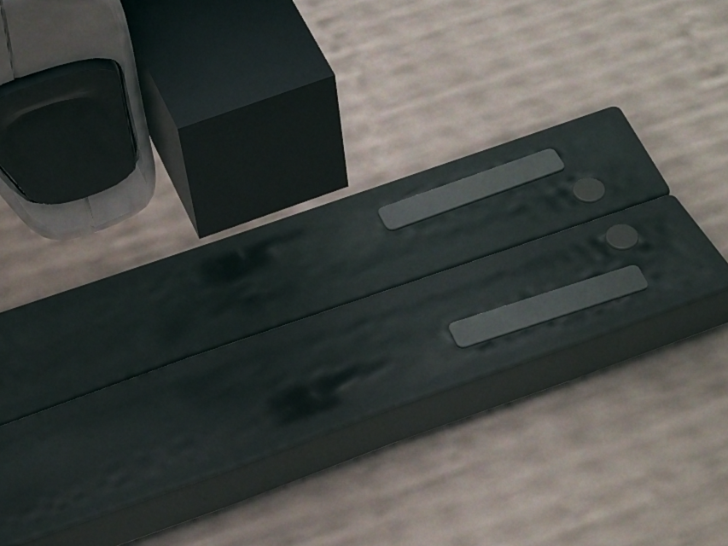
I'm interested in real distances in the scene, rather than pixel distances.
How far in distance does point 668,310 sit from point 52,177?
0.634 feet

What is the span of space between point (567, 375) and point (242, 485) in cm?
7.6

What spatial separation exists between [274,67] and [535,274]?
0.592ft

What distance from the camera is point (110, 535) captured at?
498 millimetres

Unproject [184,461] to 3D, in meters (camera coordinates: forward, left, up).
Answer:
(0.499, 0.037, -0.039)

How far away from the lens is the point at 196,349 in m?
0.518

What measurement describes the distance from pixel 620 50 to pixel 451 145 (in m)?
0.052

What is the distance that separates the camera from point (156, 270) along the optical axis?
0.534 m

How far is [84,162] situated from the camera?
367 mm

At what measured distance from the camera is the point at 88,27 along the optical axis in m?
0.342

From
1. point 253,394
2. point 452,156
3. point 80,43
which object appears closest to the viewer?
point 80,43

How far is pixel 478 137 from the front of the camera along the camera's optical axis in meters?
0.577

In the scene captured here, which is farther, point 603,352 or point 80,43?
point 603,352

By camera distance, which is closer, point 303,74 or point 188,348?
point 303,74

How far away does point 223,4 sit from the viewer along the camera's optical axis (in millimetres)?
367

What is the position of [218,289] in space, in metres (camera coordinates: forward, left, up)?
(0.529, 0.032, -0.004)

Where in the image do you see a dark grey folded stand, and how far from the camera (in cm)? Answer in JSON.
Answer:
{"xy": [124, 430], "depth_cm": 50.5}

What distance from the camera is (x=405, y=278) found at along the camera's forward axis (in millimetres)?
529
